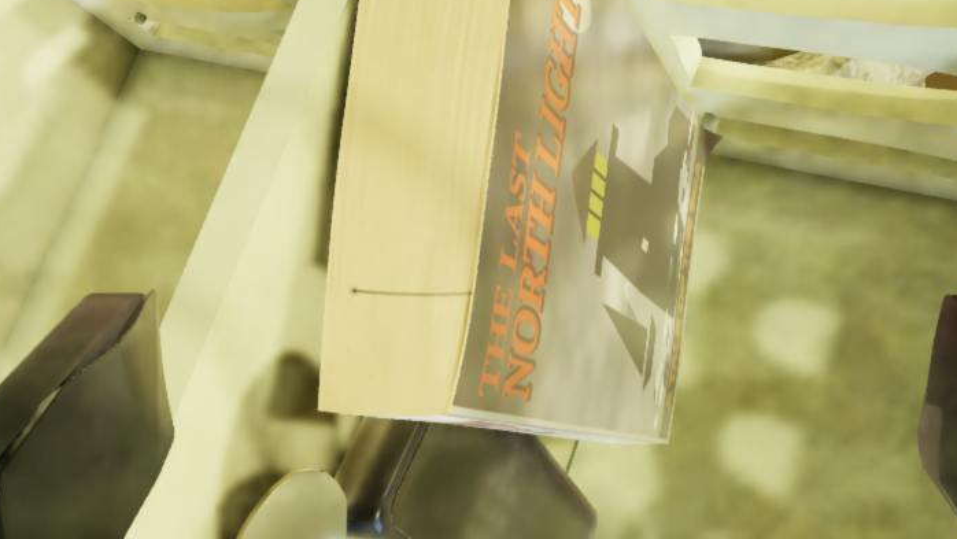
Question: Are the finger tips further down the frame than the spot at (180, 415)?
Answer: No.

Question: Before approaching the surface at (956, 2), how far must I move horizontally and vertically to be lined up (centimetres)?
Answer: Shift it 11.5 cm right and 1.5 cm up.

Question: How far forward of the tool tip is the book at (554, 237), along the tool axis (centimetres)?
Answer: That'd be 8.4 cm.

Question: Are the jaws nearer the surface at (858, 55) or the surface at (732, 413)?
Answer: Should be the surface at (858, 55).

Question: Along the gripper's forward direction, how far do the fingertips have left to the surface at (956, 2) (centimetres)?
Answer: Around 15.4 cm forward.

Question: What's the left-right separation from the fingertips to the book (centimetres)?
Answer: That's 0.7 cm right.

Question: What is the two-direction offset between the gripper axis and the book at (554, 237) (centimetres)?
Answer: Move 0.7 cm right and 2.3 cm down.

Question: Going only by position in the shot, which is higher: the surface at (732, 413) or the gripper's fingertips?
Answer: In the shot, the gripper's fingertips appear higher than the surface at (732, 413).

